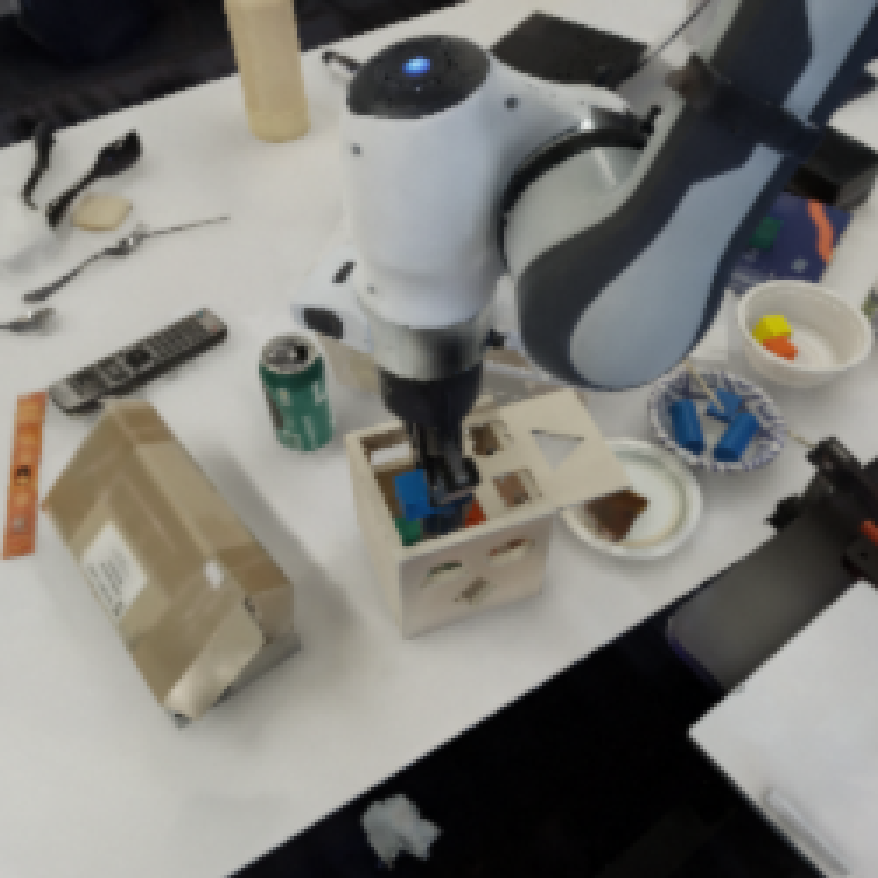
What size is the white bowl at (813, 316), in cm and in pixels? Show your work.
Physical size ≈ 14.1 cm
Opposite edges: (745, 356), (849, 304)
Apparent size = √((849 - 745)² + (356 - 304)²) = 116 px
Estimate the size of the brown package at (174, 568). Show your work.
Physical size ≈ 27.3 cm
Opposite edges: (84, 438), (252, 682)
Apparent size = √((252 - 84)² + (682 - 438)²) = 296 px
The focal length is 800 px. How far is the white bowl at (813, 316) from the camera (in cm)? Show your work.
Distance from the camera = focal length · physical size / apparent size = 800 · 14.1 / 116 = 97.2 cm
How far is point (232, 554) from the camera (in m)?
0.651
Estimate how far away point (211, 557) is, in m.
0.645
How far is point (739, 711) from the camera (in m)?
0.546
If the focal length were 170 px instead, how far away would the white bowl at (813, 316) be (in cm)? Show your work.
Distance from the camera = focal length · physical size / apparent size = 170 · 14.1 / 116 = 20.7 cm
